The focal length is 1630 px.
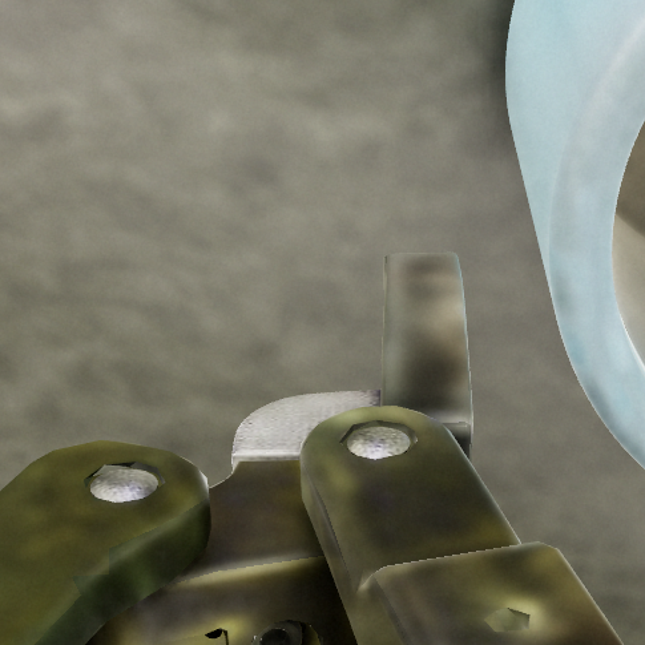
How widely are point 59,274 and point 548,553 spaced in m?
0.19

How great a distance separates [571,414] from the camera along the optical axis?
284 mm

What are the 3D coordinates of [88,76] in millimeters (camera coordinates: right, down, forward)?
(-37, -39, 261)

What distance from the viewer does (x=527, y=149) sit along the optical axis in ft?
0.68

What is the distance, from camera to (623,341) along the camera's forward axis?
7.27 inches

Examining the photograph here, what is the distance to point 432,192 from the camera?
10.54 inches

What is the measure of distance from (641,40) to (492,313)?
110mm

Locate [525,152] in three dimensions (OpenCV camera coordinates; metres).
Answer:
(0.026, -0.022, 0.210)

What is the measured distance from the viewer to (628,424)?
0.19 metres

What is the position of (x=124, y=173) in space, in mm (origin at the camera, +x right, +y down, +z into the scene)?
(-32, -24, 268)

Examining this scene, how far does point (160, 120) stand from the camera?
0.26 m

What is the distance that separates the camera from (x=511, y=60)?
23.5cm

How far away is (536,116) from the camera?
0.658ft

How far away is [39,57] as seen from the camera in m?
0.26
